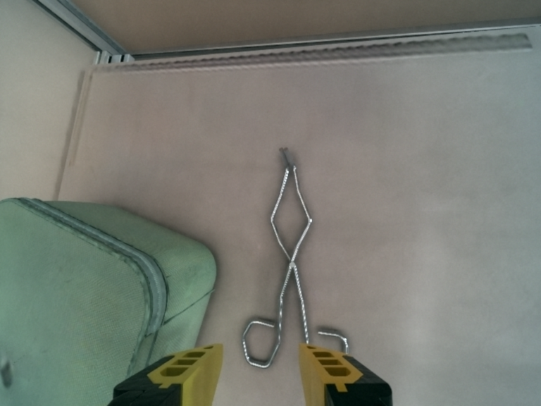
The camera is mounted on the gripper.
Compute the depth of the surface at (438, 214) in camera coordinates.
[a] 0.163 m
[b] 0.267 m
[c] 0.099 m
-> [a]
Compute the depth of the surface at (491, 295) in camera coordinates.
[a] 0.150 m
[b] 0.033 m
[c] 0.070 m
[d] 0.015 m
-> [a]
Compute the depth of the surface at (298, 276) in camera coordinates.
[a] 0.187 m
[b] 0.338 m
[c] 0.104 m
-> [a]
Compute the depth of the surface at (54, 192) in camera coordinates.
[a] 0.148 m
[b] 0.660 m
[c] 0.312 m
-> [c]
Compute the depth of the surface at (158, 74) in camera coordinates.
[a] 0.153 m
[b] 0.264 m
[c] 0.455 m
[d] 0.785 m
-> [b]
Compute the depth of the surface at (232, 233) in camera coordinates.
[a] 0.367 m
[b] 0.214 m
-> [b]
